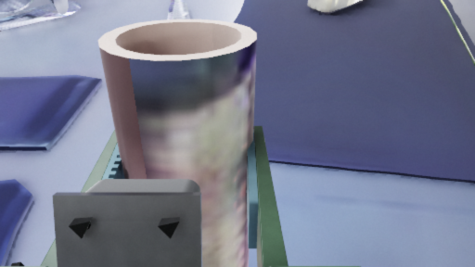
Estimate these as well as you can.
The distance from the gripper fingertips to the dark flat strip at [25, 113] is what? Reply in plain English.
roughly 33.4 centimetres
